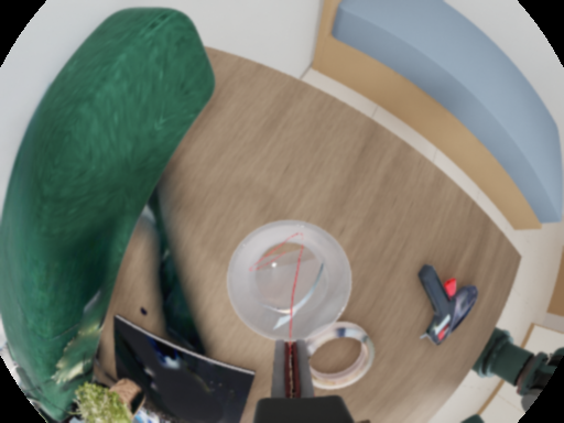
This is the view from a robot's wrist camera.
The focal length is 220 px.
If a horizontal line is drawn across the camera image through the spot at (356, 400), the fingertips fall above it.
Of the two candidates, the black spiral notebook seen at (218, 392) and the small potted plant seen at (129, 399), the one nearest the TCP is the black spiral notebook.
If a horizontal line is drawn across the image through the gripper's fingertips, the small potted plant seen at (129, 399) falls below it.
